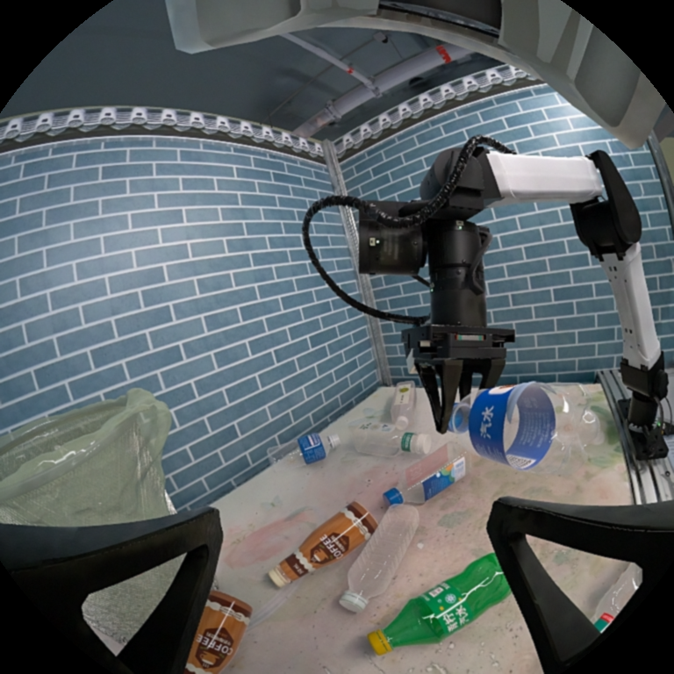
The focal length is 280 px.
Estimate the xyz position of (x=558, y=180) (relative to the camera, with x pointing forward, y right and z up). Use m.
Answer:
(0.211, 0.253, 0.179)

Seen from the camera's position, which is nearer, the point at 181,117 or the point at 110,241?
the point at 110,241

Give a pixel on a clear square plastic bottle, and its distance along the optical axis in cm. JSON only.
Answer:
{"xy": [370, 434], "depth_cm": 53.8}

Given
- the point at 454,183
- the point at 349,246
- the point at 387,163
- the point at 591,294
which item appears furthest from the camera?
the point at 349,246

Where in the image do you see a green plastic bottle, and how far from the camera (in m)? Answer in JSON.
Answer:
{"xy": [457, 597], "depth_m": 0.160}

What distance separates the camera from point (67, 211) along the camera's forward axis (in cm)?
30.7

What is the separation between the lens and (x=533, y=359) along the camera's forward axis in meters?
0.660

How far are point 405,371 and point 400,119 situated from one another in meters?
0.858

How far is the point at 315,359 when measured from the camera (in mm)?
772

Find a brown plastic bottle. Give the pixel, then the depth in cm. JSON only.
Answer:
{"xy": [322, 539], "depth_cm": 29.1}

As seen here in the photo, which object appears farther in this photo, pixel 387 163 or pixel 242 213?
pixel 387 163

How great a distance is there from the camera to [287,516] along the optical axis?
412mm

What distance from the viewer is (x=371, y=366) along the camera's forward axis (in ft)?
3.201

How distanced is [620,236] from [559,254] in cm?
41.2

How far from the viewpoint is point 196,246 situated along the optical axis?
527 mm

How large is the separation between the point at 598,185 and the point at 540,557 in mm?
461

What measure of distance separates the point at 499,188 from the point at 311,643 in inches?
20.53

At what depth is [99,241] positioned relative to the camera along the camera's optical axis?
0.368 metres

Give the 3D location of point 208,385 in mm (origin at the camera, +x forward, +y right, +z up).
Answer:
(535, -269, -102)

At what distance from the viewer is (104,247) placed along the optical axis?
377 mm
